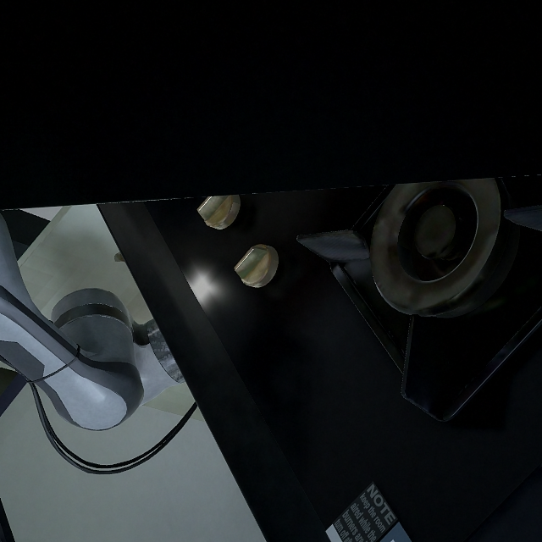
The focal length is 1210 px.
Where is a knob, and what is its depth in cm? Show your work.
Position in the image: (262, 256)
Opposite edges: (243, 283), (274, 248)
Apparent size = √((274 - 243)² + (283 - 248)²) = 47 px
True size ≈ 4.4 cm
Distance from the camera = focal length × true size / apparent size = 1210 × 4.4 / 47 = 113.3 cm
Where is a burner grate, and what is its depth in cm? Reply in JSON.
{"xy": [420, 378], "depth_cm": 93.2}
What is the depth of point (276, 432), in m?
1.093
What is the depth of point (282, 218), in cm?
116.8
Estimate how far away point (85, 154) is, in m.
0.462
